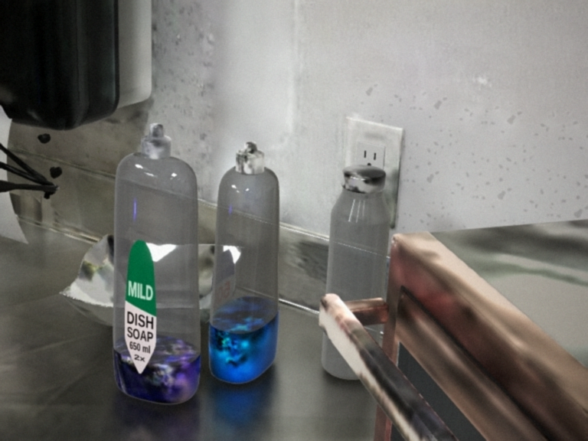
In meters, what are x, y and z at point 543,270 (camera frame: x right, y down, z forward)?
(0.133, 0.027, 0.546)

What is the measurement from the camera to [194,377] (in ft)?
3.296

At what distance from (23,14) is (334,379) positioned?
1.645 ft

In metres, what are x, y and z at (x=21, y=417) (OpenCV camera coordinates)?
(-0.260, 0.188, 0.974)

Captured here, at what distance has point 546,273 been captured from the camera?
21.35 inches

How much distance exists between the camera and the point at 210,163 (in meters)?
1.239

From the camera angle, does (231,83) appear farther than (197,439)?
Yes

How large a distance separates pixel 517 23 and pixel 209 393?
0.475 m

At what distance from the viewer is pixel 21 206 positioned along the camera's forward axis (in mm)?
1440

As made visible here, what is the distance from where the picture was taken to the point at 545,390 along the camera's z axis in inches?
17.35

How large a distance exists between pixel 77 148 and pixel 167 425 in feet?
1.665

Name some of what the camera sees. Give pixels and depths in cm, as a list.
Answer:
- clear soap bottle (238,201): 98.5 cm
- dish soap bottle (158,211): 93.3 cm

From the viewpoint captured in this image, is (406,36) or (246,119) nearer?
(406,36)

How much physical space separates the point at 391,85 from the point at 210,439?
410mm

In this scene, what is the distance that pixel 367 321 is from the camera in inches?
22.55

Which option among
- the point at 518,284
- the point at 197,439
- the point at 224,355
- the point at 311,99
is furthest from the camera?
the point at 311,99

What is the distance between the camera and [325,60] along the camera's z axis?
1111mm

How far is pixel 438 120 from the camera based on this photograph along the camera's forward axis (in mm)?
1058
